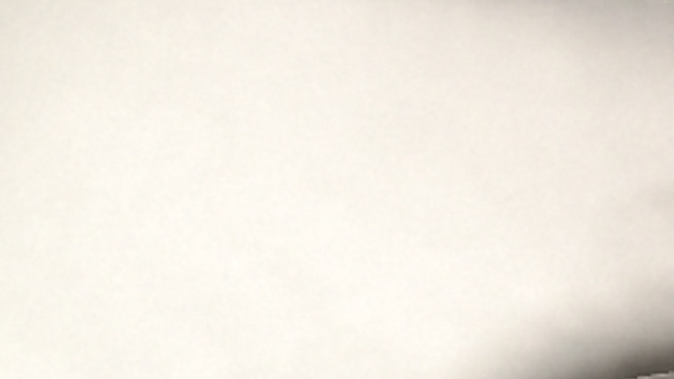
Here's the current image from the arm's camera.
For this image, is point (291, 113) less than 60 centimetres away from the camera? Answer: yes
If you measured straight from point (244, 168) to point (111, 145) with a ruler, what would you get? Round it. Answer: 2 centimetres
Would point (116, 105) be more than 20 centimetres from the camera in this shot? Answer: yes
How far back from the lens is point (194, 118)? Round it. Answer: 25 centimetres
